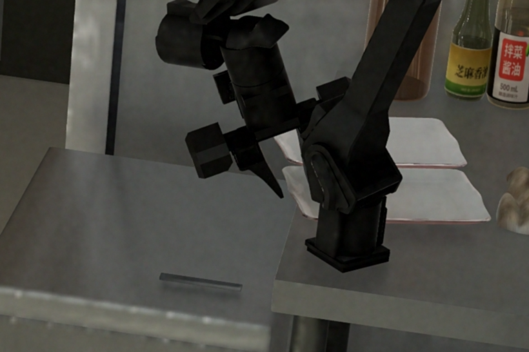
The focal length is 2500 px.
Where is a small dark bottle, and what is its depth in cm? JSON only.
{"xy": [464, 77], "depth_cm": 296.1}
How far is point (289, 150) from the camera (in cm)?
276.8
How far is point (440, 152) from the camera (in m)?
2.82
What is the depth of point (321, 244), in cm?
252.4
